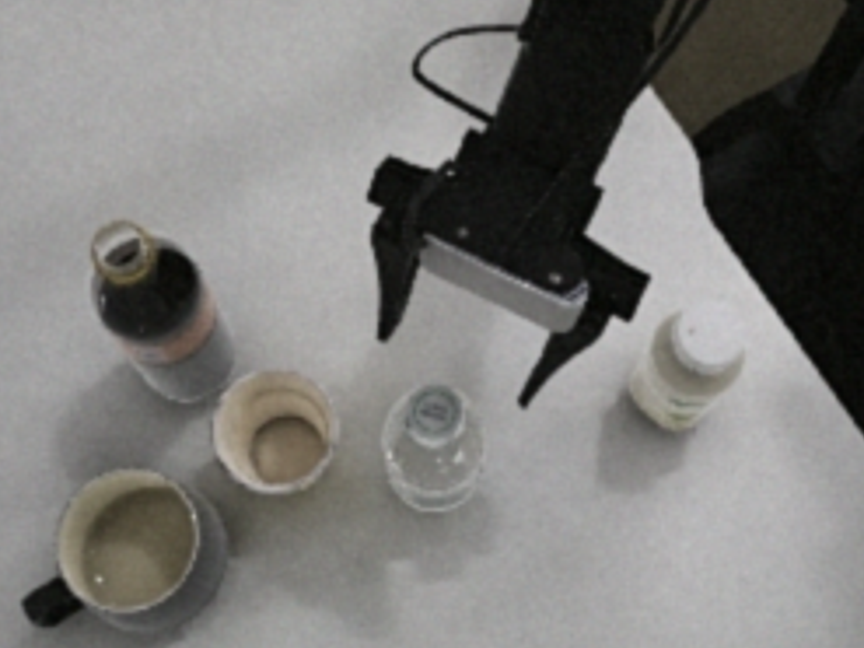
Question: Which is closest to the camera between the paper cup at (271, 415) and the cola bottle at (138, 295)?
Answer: cola bottle

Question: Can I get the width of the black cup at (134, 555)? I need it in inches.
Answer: 3.9

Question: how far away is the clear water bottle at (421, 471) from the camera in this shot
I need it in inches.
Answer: 32.7

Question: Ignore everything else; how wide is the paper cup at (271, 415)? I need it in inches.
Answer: 3.0

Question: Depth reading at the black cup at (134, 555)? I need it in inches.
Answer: 36.7

